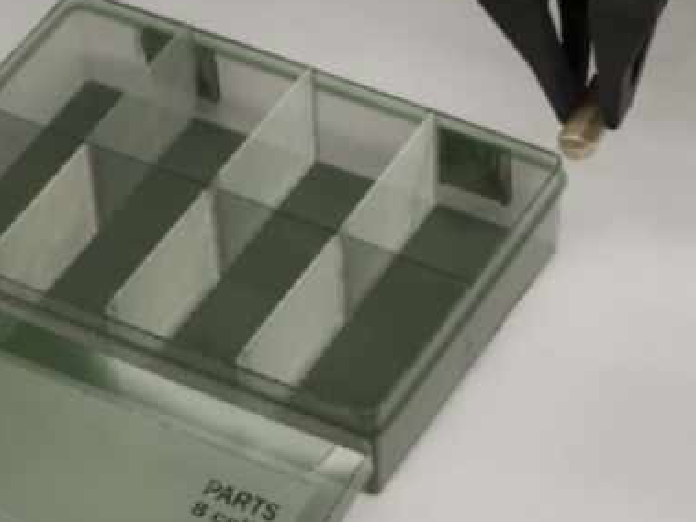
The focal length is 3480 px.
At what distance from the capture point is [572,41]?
1.086 metres

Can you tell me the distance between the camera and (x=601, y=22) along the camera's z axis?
1.030 metres

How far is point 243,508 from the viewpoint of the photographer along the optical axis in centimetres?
105.5

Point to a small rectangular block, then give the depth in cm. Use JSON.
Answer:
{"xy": [594, 127], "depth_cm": 108.6}

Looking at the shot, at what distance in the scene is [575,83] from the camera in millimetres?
1087

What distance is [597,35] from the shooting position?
103.8 cm

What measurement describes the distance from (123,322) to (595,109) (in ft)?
0.532

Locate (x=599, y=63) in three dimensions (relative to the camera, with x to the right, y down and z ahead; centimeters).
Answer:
(7.6, -6.0, 105.3)

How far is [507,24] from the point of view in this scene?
104.6 centimetres

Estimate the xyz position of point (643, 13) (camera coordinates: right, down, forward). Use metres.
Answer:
(0.087, -0.072, 1.019)

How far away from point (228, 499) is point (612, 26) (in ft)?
0.604

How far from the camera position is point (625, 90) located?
107.3cm

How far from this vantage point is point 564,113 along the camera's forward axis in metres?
1.084
